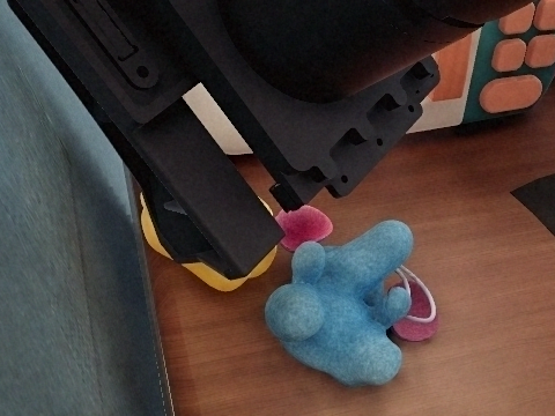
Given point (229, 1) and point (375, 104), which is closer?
point (229, 1)

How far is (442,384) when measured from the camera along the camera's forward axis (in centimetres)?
27.3

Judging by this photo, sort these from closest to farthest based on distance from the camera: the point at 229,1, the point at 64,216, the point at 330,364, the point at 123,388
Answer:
the point at 229,1 → the point at 330,364 → the point at 123,388 → the point at 64,216

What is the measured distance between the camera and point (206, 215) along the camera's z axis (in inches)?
8.00

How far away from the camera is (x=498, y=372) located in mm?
277

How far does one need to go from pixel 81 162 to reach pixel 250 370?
0.211m

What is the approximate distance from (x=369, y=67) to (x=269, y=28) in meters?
0.027

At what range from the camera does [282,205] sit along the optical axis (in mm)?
207

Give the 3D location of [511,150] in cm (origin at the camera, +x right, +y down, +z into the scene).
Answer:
(12.9, -3.2, 39.3)

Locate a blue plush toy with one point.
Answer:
[331,292]

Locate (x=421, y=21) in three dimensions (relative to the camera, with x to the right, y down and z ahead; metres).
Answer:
(0.032, -0.041, 0.157)

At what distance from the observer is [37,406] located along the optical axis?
0.209 metres

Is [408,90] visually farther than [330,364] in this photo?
No

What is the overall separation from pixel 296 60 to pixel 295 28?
0.010 meters

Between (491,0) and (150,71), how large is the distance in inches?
3.62

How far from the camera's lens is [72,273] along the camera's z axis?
0.311 metres

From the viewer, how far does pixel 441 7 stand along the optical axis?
151 mm

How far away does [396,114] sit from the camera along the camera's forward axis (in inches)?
8.96
